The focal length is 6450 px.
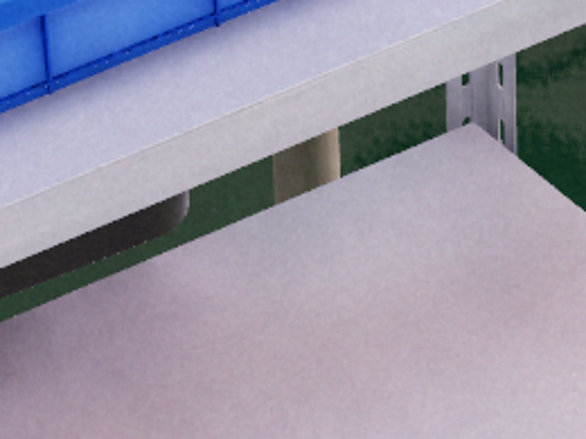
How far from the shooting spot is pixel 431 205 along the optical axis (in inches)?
179.47

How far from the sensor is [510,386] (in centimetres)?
439.1

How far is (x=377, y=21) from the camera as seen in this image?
397.2 cm

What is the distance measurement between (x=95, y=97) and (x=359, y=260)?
618mm

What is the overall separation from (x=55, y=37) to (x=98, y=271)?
1570 millimetres

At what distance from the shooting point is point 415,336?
4438 mm

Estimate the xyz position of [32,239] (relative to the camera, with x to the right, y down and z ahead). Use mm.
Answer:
(-152, 12, 3779)

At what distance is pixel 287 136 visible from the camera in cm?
386.3

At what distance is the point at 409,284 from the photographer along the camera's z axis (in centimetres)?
448.5

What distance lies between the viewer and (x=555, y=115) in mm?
5650

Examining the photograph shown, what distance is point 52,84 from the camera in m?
3.93

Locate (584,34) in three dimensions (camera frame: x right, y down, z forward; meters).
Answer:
(0.260, -0.165, 5.753)

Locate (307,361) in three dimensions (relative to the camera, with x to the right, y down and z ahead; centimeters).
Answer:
(1.0, 9.7, 441.8)

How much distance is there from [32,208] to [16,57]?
0.544 ft

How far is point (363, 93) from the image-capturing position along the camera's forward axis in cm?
388.5

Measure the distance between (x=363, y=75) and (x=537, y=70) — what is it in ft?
6.03
